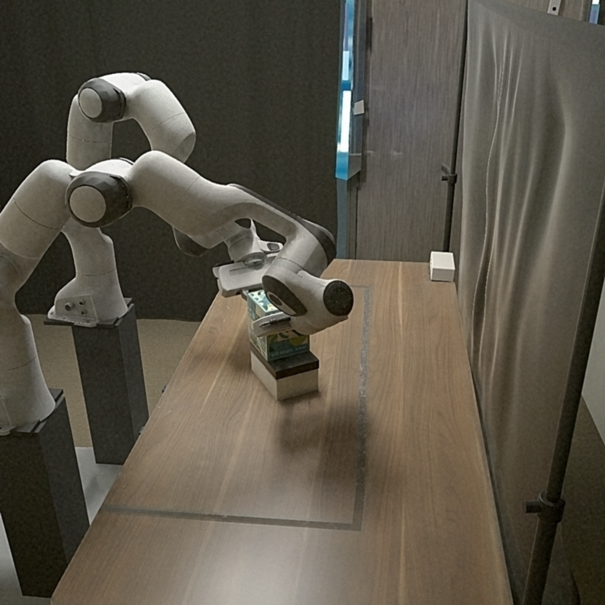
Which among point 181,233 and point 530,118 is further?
point 181,233

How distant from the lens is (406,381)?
1672 mm

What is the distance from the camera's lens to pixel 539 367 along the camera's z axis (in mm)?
1004

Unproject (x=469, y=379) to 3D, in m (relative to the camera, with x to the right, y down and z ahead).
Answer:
(0.408, 0.187, 1.678)

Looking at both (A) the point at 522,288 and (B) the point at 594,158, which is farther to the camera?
(A) the point at 522,288

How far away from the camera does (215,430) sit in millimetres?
1503

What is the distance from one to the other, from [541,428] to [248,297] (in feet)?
2.69

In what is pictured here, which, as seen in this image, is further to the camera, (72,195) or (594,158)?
(72,195)

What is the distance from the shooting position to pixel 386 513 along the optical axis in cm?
127.0

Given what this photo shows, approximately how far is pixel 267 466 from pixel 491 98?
1.02 metres

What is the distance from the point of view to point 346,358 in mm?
1772

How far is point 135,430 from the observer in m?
2.13

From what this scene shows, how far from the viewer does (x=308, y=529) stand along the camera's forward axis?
1237 millimetres

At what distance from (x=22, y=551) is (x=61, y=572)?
0.11 m

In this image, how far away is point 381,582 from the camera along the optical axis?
3.705ft

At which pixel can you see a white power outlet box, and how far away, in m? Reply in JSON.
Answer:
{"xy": [444, 266], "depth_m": 2.180}

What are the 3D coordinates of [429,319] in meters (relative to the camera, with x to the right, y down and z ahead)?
(0.363, 0.050, 1.958)

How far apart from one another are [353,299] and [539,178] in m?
0.41
